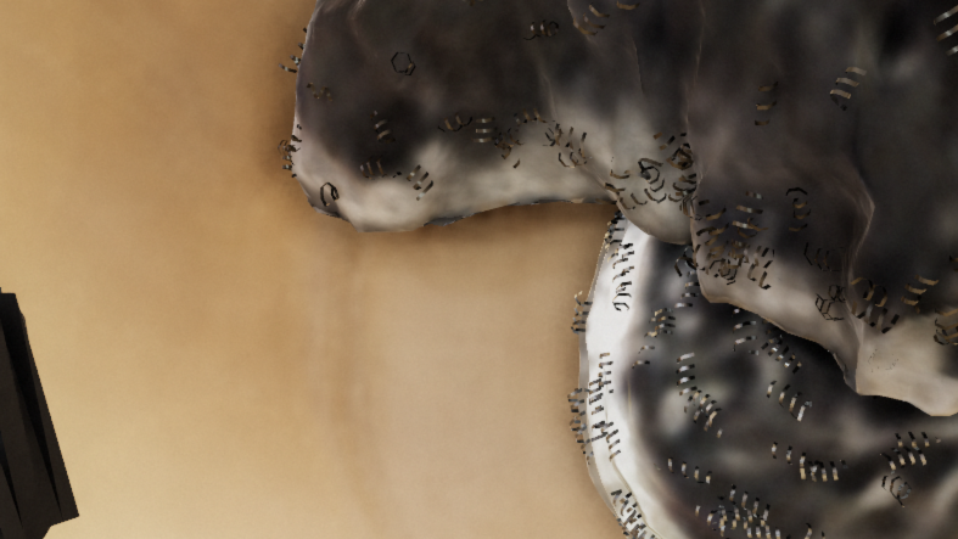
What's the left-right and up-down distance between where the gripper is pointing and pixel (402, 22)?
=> 3.6 cm left; 1.8 cm up
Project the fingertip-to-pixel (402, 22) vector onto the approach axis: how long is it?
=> 7.6 cm
